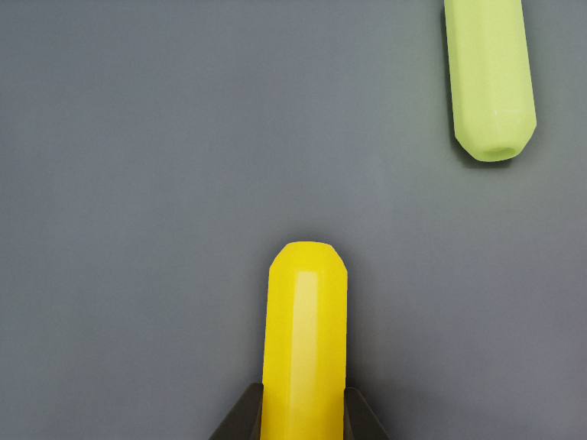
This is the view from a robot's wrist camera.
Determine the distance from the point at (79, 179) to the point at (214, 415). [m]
around 0.070 m
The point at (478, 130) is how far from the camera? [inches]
around 4.5 in
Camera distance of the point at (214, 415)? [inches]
around 4.5 in
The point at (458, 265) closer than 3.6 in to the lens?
nope
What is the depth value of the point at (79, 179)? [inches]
around 5.1 in
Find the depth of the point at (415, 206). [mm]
around 126 mm
